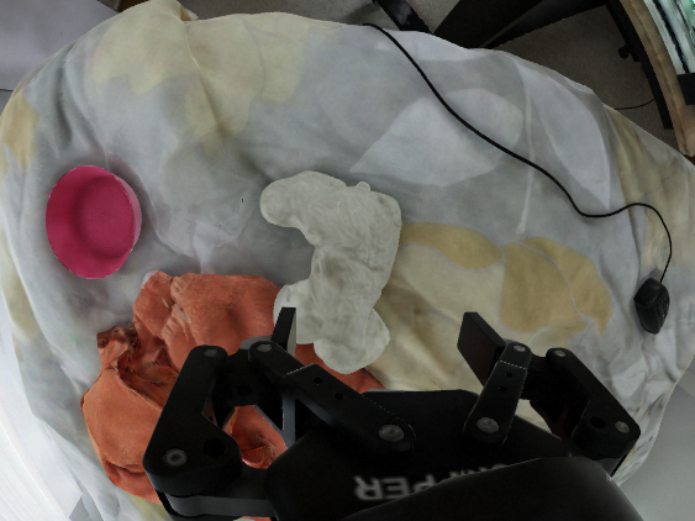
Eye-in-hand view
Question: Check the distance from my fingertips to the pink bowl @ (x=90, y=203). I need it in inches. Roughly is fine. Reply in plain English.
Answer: Measured from the fingertips, the pink bowl @ (x=90, y=203) is 14 in away.

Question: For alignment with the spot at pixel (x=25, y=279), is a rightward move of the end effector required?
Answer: No

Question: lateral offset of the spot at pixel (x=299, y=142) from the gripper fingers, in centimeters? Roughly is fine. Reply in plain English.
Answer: The TCP must translate sideways to align with the spot at pixel (x=299, y=142), by 5 cm left.

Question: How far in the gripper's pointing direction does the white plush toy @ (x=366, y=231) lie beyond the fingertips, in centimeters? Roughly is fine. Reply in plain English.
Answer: Along the tool axis, the white plush toy @ (x=366, y=231) sits beyond the tool tip by 8 cm.

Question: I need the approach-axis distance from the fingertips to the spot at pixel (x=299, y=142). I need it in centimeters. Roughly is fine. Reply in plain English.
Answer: Depth-wise, along the approach, the spot at pixel (x=299, y=142) lies in front of the fingers by 15 cm.

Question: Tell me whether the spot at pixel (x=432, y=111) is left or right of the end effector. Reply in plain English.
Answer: With respect to the fingers, the spot at pixel (x=432, y=111) is located on the right.

